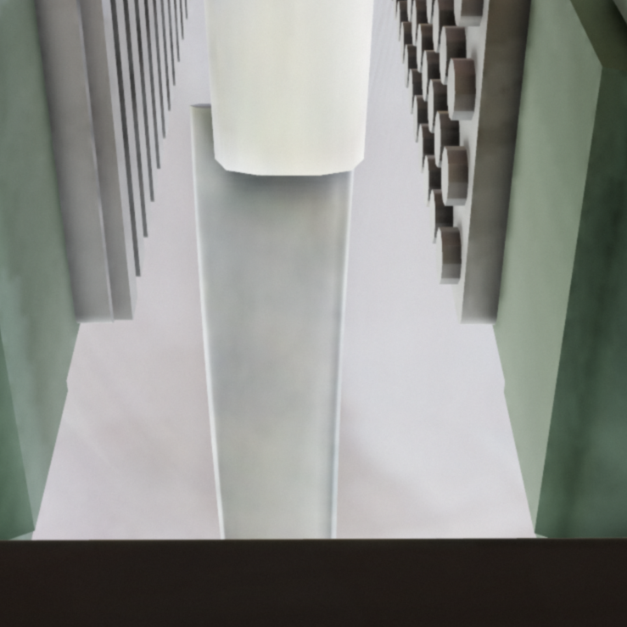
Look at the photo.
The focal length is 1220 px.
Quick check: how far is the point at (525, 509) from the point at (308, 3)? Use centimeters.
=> About 13.8 centimeters
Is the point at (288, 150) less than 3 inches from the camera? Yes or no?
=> No
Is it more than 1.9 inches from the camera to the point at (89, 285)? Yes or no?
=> Yes
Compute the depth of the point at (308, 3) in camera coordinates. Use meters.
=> About 0.115 meters
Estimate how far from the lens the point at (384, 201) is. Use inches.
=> About 7.5 inches
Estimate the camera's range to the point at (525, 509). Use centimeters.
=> About 23.0 centimeters
